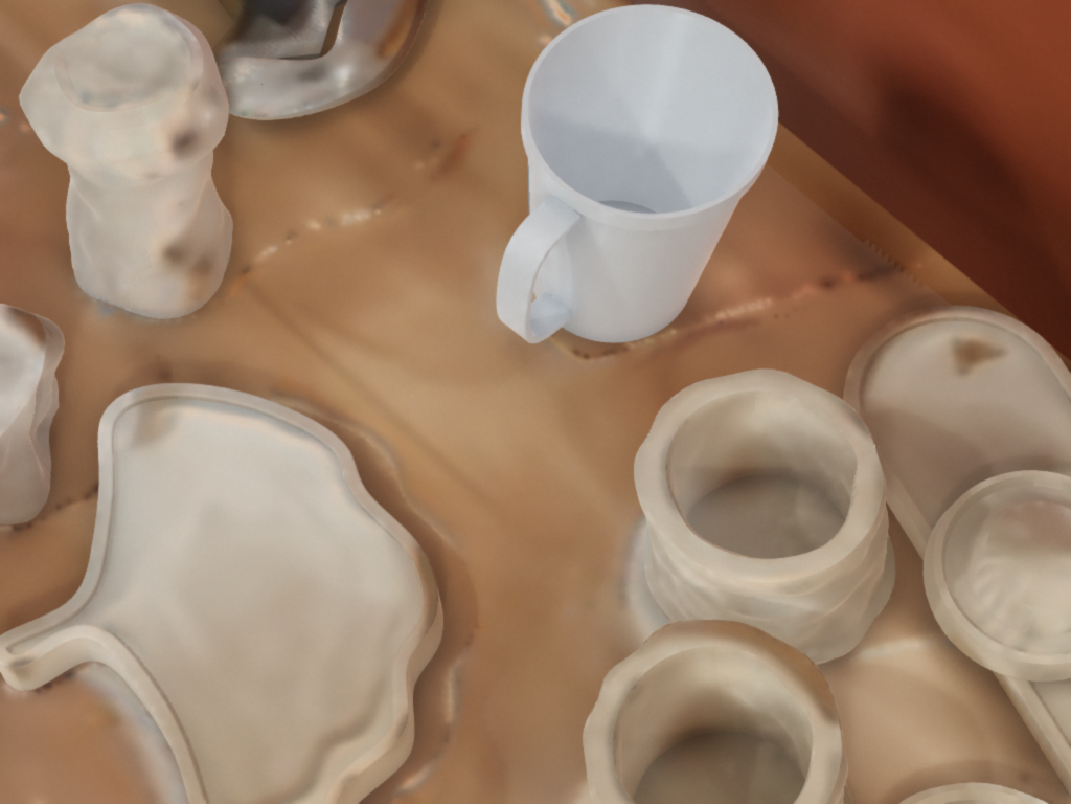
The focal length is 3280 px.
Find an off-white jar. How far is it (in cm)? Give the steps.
Location: (771, 456)
Edge pixels: (646, 533), (885, 504)
Span in the image = sqrt((885 - 646)^2 + (533 - 504)^2) = 241 px
True span ≈ 7.7 cm
Distance = focal length * true span / span in the image = 3280 * 7.7 / 241 = 104.8 cm
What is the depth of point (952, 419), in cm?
111.2
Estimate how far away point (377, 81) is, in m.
1.195
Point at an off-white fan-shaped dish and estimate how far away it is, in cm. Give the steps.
Location: (246, 550)
Edge pixels: (93, 537), (413, 686)
Span in the image = sqrt((413 - 93)^2 + (686 - 537)^2) = 353 px
True span ≈ 12.1 cm
Distance = focal length * true span / span in the image = 3280 * 12.1 / 353 = 112.4 cm
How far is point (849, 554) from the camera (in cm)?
102.1
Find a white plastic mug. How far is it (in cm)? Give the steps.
Location: (657, 132)
Edge pixels: (619, 342), (664, 5)
Span in the image = sqrt((664 - 619)^2 + (342 - 5)^2) = 340 px
True span ≈ 11.7 cm
Distance = focal length * true span / span in the image = 3280 * 11.7 / 340 = 112.9 cm
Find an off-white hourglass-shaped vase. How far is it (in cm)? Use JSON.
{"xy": [107, 119], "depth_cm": 106.6}
